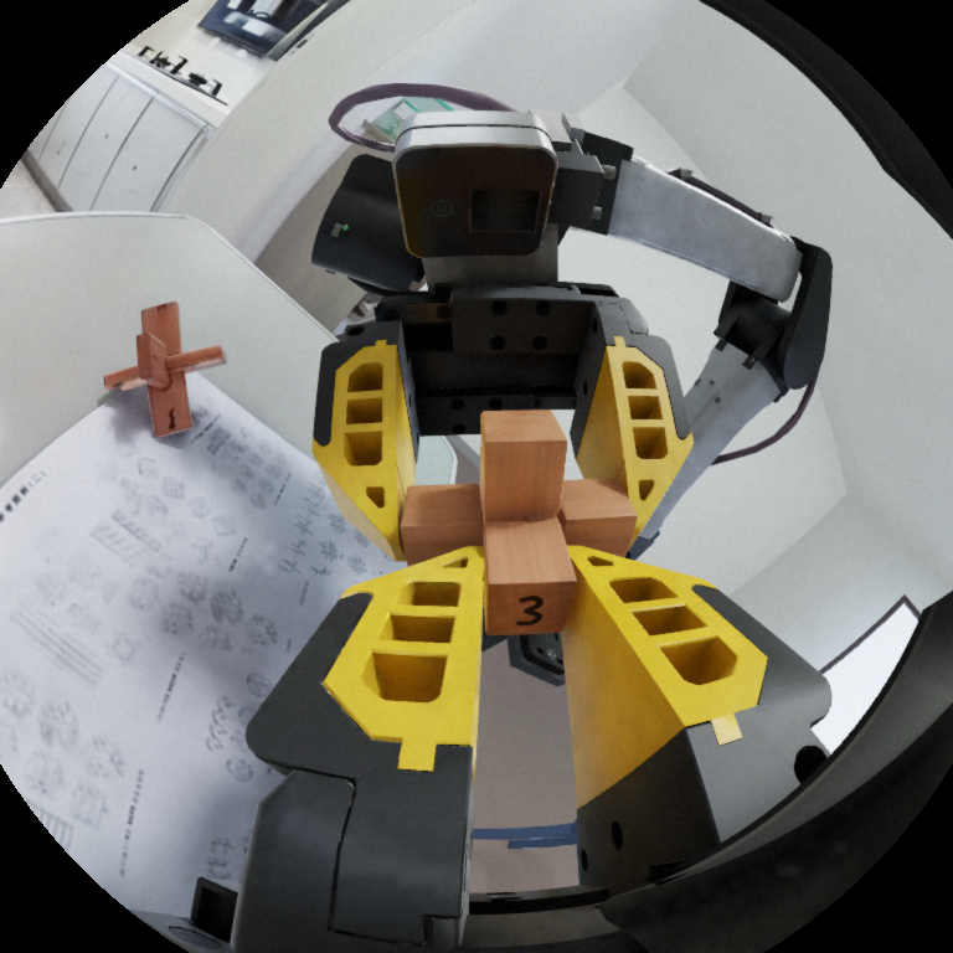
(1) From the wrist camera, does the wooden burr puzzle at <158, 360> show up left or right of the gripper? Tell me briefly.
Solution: To grasp the wooden burr puzzle at <158, 360>, the jaws have to slide left.
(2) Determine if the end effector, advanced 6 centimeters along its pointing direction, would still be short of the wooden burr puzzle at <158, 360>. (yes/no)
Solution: yes
